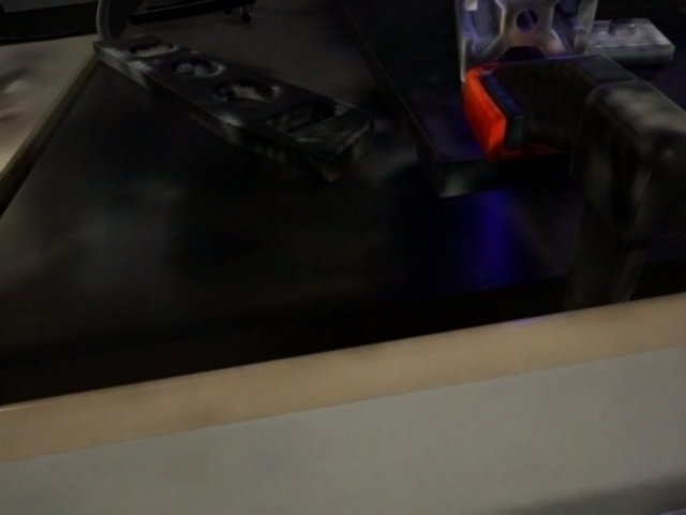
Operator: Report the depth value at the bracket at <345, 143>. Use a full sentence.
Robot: From the viewpoint of this photo, the bracket at <345, 143> is 18.0 cm away.
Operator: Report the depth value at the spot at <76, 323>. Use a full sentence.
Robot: From the viewpoint of this photo, the spot at <76, 323> is 13.5 cm away.
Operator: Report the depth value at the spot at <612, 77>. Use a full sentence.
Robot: From the viewpoint of this photo, the spot at <612, 77> is 10.9 cm away.
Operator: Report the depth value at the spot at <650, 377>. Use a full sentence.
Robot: From the viewpoint of this photo, the spot at <650, 377> is 7.8 cm away.
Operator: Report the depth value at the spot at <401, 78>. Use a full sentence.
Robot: From the viewpoint of this photo, the spot at <401, 78> is 21.2 cm away.
